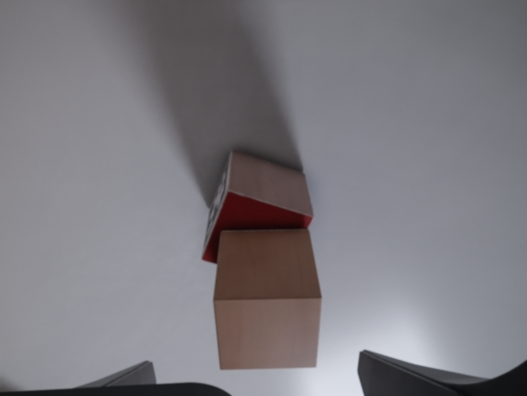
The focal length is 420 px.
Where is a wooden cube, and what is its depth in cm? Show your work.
Pixel: (255, 283)
Edge pixels: (265, 229), (269, 369)
Size in the image = sqrt((269 - 265)**2 + (369 - 229)**2) = 140 px
Real size ~ 5.6 cm
Depth = focal length * real size / size in the image = 420 * 5.6 / 140 = 16.8 cm
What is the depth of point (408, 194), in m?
0.229
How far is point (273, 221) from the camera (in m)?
0.186
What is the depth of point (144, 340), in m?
0.283
